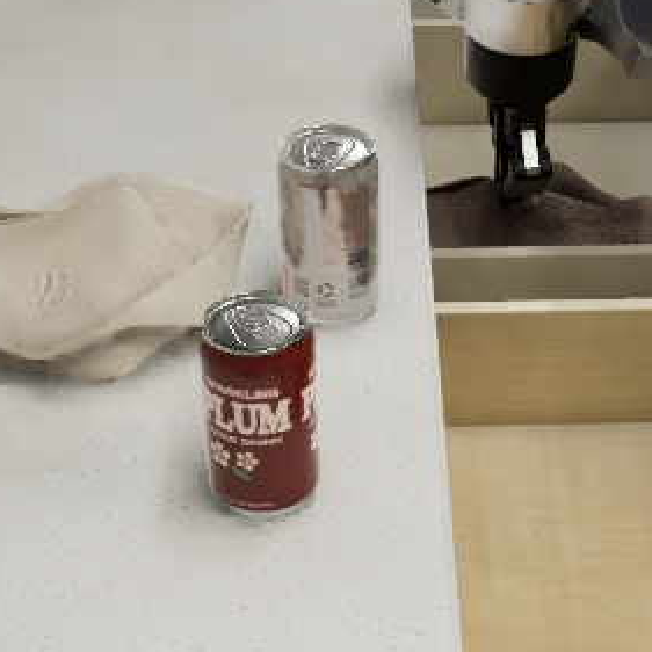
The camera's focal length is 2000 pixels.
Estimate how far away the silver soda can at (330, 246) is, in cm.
115.4
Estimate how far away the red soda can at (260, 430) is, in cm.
101.8
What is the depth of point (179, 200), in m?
1.222
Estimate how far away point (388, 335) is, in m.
1.157
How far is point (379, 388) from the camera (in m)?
1.113
